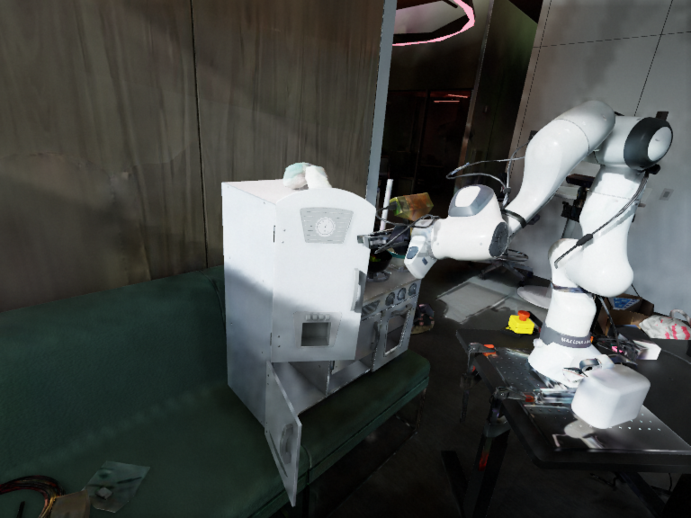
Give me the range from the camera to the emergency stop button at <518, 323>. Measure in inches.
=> 49.9 inches
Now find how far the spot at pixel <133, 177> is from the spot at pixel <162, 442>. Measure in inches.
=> 34.9 inches
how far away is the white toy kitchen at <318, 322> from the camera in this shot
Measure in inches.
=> 39.2 inches
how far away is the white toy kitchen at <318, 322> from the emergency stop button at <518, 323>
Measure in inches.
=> 29.8 inches
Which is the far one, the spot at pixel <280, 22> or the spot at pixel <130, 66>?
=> The spot at pixel <280, 22>
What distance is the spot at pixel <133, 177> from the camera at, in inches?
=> 47.9 inches
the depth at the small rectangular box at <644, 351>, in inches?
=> 47.6 inches
